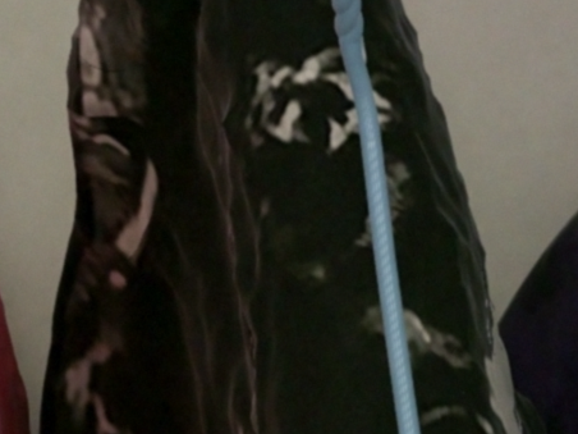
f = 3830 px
(1) I want to know how far the spot at pixel (273,225) is from the camera. (Unit: centimetres) A rough figure will do.
Solution: around 88 centimetres
(2) Would the spot at pixel (122,380) be farther from the viewpoint than the spot at pixel (9,97)? Answer yes or no.
Solution: no
(3) What depth would a depth sensor at the camera report for the spot at pixel (141,69) (centimetres)? A rough figure will do.
Solution: around 98 centimetres
(4) Which one is deeper in the image, the spot at pixel (328,141) or the spot at pixel (538,350)?
Solution: the spot at pixel (538,350)
(5) Compute the depth of the spot at pixel (146,197) in camera coordinates. (Unit: centimetres) A rough figure will do.
Solution: around 100 centimetres
